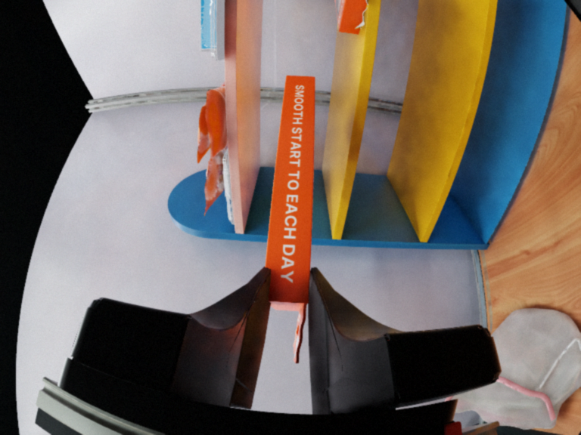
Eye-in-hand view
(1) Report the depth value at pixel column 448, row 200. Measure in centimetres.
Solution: approximately 45.7 cm
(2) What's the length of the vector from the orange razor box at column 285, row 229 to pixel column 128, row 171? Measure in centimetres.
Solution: approximately 51.5 cm
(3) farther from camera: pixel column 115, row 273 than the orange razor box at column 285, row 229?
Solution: yes
